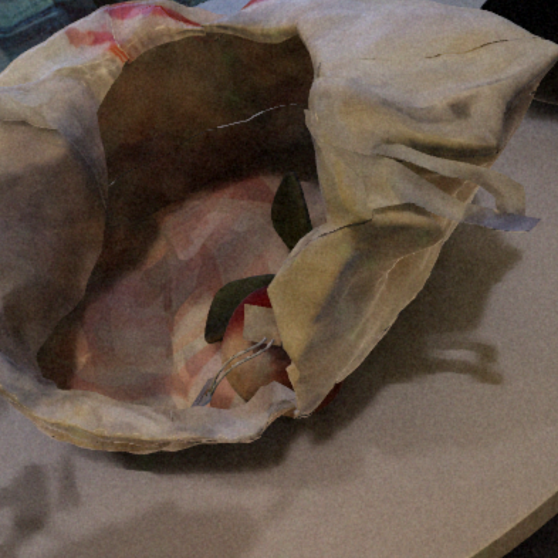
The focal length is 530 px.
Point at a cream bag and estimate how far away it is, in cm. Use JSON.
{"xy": [128, 84], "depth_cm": 45.8}
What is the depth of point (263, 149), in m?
0.509
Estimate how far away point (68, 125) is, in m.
0.354
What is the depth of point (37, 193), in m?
0.347
